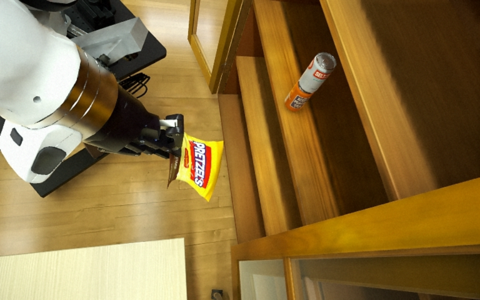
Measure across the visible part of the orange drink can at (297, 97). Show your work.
True size ≈ 5.6 cm
Opposite edges: (290, 91), (304, 103)
Size in the image = sqrt((304 - 290)^2 + (103 - 91)^2) = 18 px
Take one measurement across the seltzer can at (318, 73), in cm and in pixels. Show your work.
True size ≈ 5.5 cm
Opposite edges: (309, 65), (325, 79)
Size in the image = sqrt((325 - 309)^2 + (79 - 65)^2) = 21 px
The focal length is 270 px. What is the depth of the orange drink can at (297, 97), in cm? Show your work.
Distance = focal length * true size / size in the image = 270 * 5.6 / 18 = 84.0 cm
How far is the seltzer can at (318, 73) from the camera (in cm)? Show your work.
Distance = focal length * true size / size in the image = 270 * 5.5 / 21 = 70.7 cm
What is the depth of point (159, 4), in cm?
190.9
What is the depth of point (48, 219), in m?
1.24
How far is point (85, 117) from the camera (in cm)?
24.2
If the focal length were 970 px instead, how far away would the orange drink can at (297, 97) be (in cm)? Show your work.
Distance = focal length * true size / size in the image = 970 * 5.6 / 18 = 301.8 cm
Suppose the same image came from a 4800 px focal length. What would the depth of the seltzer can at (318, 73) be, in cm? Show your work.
Distance = focal length * true size / size in the image = 4800 * 5.5 / 21 = 1257.1 cm
